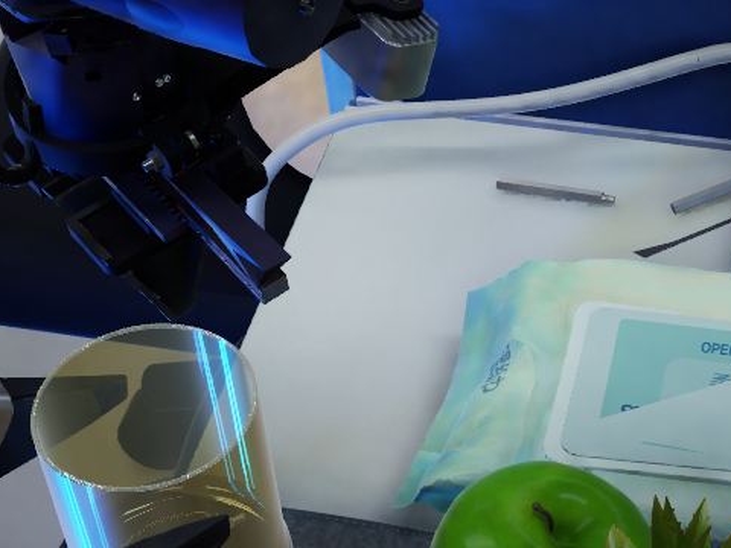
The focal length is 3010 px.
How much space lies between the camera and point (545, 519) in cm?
101.0

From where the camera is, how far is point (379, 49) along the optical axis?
944 mm

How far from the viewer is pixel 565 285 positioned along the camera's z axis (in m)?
1.139

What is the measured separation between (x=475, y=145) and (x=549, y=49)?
56mm

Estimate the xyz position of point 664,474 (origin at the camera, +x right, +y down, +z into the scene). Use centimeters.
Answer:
(10.7, 7.2, 107.5)

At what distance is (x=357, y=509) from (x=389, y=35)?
0.263 m

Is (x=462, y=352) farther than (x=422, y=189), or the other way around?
(x=422, y=189)

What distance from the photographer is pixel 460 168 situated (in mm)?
1272

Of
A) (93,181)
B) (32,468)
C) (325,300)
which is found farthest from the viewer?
(32,468)

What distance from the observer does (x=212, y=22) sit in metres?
0.822

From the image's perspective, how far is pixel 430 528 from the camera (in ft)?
3.720

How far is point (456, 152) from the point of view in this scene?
1279 mm

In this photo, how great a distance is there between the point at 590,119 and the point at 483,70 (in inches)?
1.96

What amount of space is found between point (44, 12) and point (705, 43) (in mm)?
424

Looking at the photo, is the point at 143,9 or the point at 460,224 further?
the point at 460,224

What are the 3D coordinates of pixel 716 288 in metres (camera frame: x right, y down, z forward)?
(0.131, 0.005, 1.125)

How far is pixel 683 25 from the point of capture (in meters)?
1.223

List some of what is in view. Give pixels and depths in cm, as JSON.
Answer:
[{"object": "thin grey rod", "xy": [553, 189], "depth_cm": 124.9}, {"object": "clear cup", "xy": [118, 445], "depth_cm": 107.1}]
